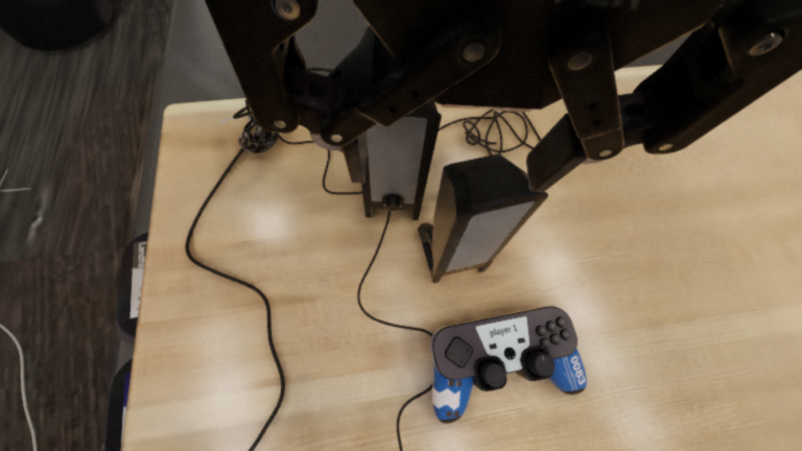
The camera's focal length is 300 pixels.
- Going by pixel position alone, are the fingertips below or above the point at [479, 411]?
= above
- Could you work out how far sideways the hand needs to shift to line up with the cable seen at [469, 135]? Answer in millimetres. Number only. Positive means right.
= 73
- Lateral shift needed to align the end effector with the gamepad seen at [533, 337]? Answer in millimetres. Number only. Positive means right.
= 110
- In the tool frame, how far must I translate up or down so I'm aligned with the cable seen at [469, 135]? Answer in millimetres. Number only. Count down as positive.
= -153
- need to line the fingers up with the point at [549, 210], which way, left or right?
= right
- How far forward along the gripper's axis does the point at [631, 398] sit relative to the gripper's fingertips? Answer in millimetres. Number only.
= 184
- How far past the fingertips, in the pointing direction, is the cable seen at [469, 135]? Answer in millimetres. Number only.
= 172
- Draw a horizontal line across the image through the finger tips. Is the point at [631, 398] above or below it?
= below
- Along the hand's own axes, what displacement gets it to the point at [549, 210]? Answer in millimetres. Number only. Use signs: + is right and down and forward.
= [171, -58, 185]
